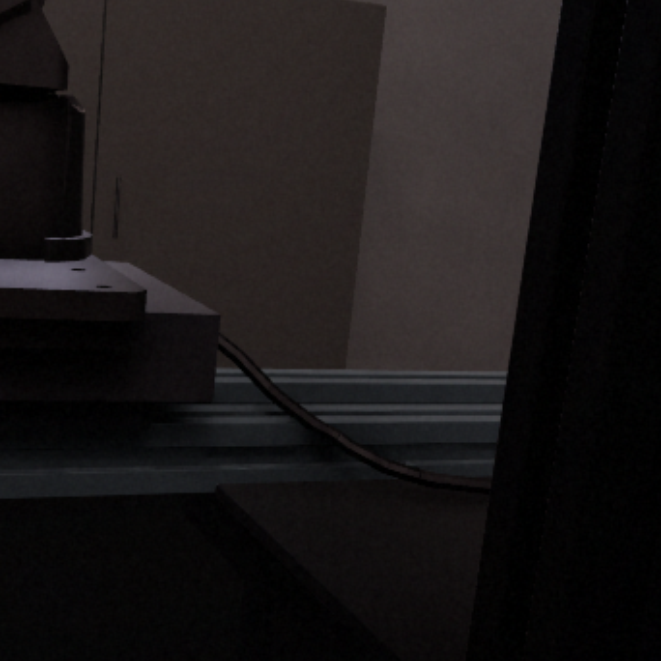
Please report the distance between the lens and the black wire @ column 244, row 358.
48.3 centimetres.

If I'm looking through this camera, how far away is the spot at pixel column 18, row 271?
40.5 centimetres.

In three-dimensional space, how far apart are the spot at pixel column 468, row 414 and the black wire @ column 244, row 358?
11.6 centimetres.

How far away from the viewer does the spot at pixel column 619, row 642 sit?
23.3 centimetres.

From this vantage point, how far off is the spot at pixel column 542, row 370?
23.0 centimetres.

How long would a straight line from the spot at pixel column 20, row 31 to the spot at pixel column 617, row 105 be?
26.5 centimetres.

